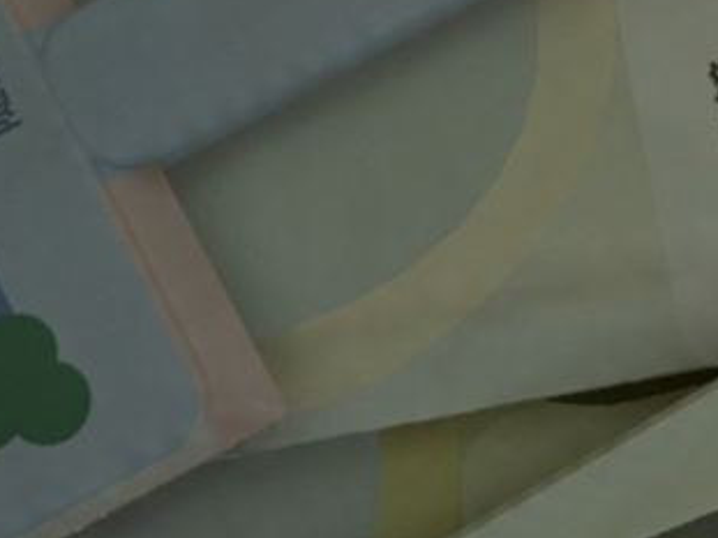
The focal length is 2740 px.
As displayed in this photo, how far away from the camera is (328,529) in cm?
32.7

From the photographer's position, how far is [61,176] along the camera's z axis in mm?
327

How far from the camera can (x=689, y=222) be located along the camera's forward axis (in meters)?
0.323

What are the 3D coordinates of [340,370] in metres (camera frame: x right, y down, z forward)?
(-0.002, 0.012, 0.326)

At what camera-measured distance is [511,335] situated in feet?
1.064

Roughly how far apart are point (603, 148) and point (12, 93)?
0.233 ft

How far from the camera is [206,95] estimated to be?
0.328 meters

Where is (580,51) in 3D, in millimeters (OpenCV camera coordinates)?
(27, -26, 331)

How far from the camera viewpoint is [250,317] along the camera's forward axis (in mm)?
327

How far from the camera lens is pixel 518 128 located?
329 millimetres

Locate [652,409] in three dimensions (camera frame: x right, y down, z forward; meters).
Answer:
(0.035, 0.017, 0.325)

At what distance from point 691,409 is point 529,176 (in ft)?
0.118

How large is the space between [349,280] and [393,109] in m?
0.022

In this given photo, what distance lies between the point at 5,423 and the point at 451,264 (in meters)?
0.055

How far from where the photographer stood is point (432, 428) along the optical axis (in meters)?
0.329

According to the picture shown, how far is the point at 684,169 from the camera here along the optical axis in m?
0.325
